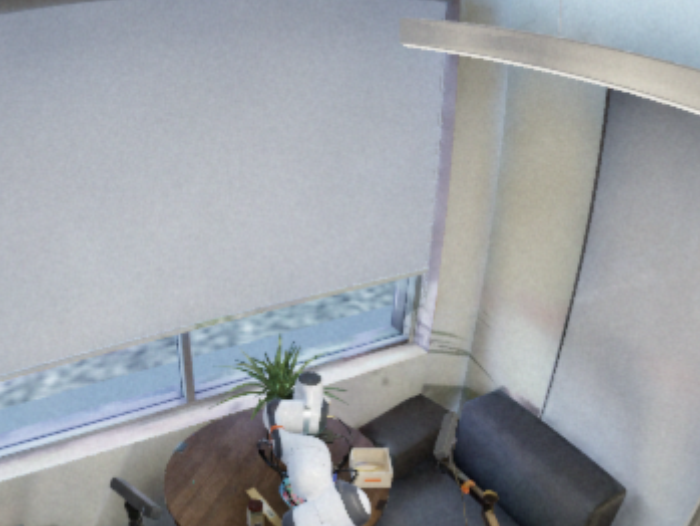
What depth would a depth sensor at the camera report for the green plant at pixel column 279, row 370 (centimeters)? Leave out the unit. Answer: 209
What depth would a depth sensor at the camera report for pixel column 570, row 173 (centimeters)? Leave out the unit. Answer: 258
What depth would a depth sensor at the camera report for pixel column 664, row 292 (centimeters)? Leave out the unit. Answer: 226
